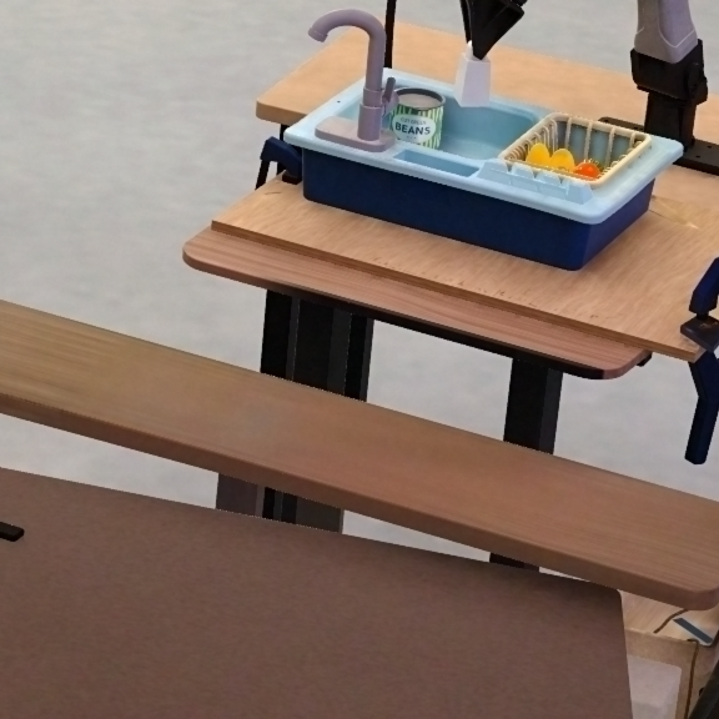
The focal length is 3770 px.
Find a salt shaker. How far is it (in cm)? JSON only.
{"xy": [469, 94], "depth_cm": 435.5}
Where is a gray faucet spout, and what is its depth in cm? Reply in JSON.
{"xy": [351, 15], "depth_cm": 422.6}
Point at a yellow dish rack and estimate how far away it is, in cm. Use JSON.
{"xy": [632, 154], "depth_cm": 433.6}
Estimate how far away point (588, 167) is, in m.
4.34
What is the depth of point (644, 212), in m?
4.41
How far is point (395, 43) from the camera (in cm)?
498.4
